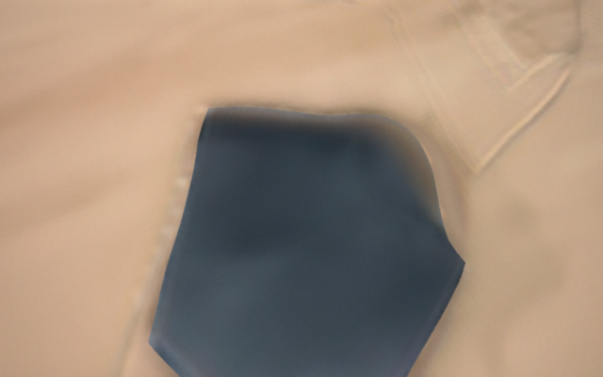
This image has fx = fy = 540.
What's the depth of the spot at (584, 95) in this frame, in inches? approx. 6.9 in
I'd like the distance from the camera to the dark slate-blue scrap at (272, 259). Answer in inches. approx. 5.3 in
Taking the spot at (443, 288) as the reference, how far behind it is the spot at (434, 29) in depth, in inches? approx. 1.8 in
